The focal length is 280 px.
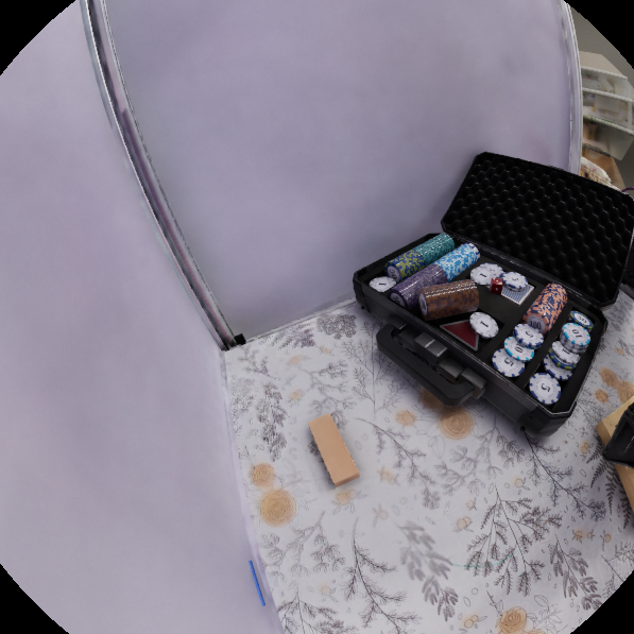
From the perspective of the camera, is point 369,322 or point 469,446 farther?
point 369,322

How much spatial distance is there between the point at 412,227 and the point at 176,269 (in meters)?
0.424

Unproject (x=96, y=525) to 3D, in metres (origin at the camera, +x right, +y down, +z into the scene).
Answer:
(-0.104, 0.097, 0.073)

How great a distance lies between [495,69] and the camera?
1.050 ft

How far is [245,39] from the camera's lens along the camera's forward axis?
22.8 cm

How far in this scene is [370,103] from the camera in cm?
33.6

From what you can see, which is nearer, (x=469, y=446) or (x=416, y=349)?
(x=469, y=446)

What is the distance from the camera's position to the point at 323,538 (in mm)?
194

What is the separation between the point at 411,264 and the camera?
38.6 cm

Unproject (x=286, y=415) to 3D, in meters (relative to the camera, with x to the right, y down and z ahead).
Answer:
(-0.036, 0.115, 0.309)

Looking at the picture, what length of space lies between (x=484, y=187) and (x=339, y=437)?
1.622ft

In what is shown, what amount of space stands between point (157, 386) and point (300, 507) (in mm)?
173

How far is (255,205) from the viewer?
38.0cm

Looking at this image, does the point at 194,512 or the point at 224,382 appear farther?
the point at 224,382

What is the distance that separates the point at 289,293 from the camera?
0.489 metres

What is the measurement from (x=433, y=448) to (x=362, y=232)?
367 mm

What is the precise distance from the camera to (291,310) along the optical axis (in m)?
0.511
